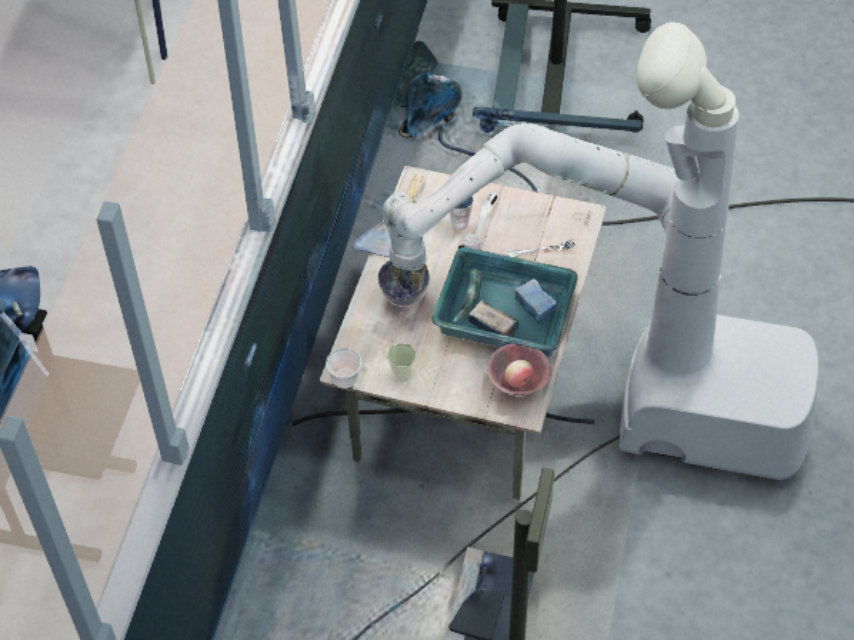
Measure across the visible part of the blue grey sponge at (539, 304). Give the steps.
Real span ≈ 11.5 cm
Edges: (522, 285), (549, 316)
Span in the image = √((549 − 522)² + (316 − 285)²) = 41 px
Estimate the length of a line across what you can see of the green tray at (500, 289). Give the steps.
Real span ≈ 34.3 cm
Edges: (443, 287), (568, 315)
Span in the image = √((568 − 443)² + (315 − 287)²) = 128 px
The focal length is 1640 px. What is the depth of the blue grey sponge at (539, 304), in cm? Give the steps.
Depth = focal length × real span ÷ span in the image = 1640 × 11.5 ÷ 41 = 460.0 cm
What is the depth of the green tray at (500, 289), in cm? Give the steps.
Depth = focal length × real span ÷ span in the image = 1640 × 34.3 ÷ 128 = 439.5 cm
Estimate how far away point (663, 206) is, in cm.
415.7
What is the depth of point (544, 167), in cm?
401.1
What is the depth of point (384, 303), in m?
4.45
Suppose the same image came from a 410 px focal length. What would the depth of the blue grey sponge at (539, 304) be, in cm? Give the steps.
Depth = focal length × real span ÷ span in the image = 410 × 11.5 ÷ 41 = 115.0 cm
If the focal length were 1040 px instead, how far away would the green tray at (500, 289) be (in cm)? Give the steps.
Depth = focal length × real span ÷ span in the image = 1040 × 34.3 ÷ 128 = 278.7 cm
